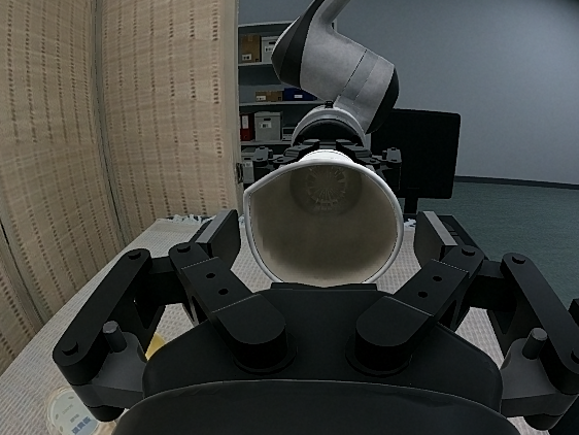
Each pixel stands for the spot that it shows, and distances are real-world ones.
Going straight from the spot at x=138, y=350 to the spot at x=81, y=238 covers 0.866 m.
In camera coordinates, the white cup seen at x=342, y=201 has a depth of 0.227 m.
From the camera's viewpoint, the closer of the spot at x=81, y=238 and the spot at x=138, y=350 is the spot at x=138, y=350.
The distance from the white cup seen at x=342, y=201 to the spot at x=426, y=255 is 0.107 m.
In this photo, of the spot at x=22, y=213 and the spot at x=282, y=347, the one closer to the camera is the spot at x=282, y=347.
